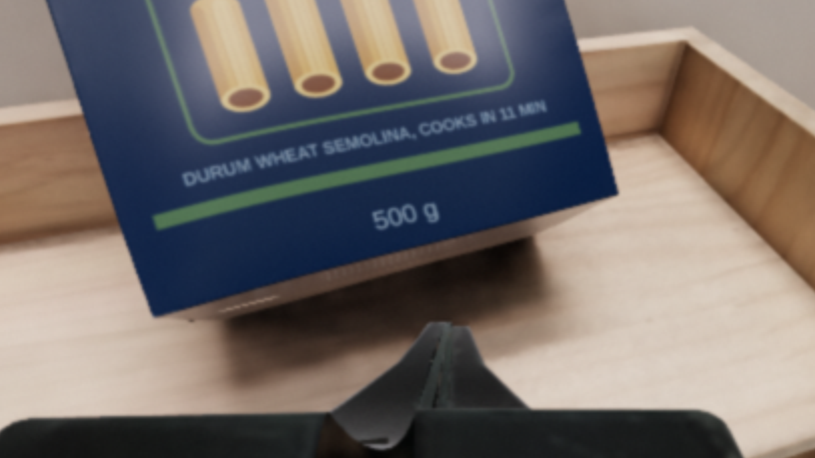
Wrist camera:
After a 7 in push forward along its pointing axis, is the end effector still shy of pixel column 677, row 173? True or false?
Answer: False.
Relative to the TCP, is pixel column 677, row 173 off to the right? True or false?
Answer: True.
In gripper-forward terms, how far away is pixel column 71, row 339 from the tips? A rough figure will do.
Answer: 1 in.
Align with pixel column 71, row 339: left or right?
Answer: Left.
